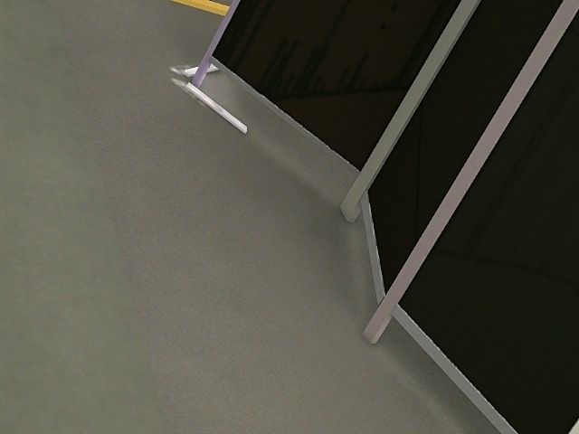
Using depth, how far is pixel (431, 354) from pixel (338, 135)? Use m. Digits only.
0.71
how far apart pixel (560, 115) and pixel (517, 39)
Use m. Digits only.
0.23
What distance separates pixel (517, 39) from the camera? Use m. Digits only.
4.06
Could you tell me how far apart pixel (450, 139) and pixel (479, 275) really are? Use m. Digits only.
0.32
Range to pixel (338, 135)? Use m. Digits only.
4.69
